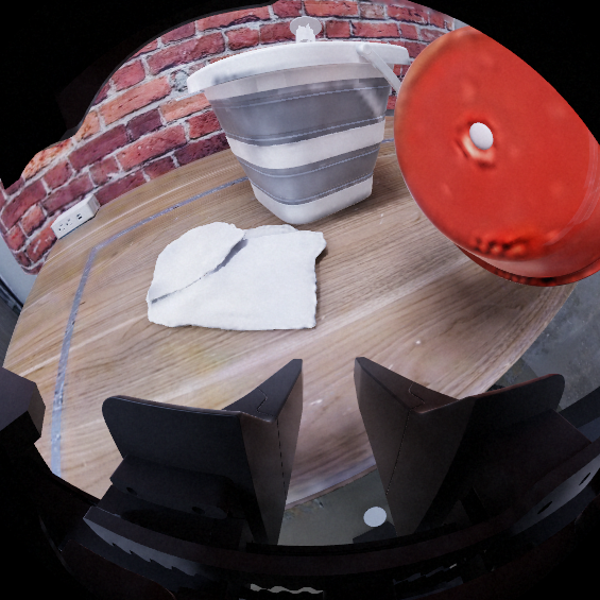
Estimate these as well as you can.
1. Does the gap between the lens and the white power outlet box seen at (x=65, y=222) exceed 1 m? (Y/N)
N
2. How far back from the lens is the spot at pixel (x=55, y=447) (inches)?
Looks like 6 in.
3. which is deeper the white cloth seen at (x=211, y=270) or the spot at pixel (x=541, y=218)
The more distant is the white cloth seen at (x=211, y=270).
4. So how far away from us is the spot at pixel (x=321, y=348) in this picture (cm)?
Roughly 20 cm.
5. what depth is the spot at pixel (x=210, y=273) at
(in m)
0.26 m from the camera.
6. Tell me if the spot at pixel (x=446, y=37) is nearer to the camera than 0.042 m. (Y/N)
N
